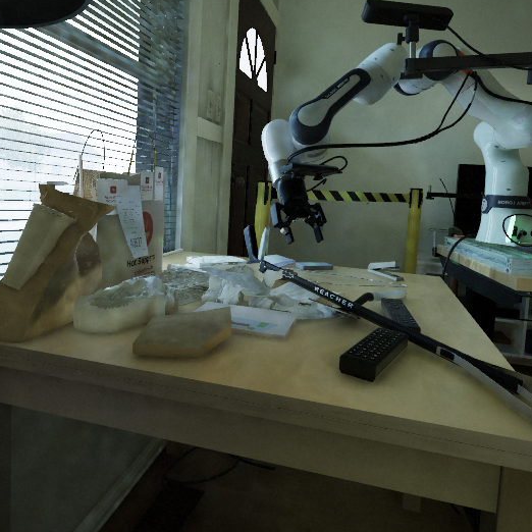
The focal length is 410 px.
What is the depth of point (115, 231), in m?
0.939
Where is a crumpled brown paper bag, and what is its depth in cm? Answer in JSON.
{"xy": [55, 252], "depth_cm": 70.8}
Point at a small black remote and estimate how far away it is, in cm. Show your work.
Pixel: (356, 364)
Edge pixels: (360, 340), (388, 366)
Size in the image = sqrt((388 - 360)^2 + (366 - 340)^2) = 38 px
True size ≈ 5.6 cm
Depth = focal length * true size / size in the image = 410 * 5.6 / 38 = 60.4 cm
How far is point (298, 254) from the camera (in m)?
3.003
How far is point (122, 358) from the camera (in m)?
0.614
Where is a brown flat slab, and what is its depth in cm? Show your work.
Pixel: (172, 340)
Edge pixels: (132, 343), (231, 330)
Size in the image = sqrt((231 - 132)^2 + (343 - 330)^2) = 100 px
True size ≈ 15.5 cm
Depth = focal length * true size / size in the image = 410 * 15.5 / 100 = 63.5 cm
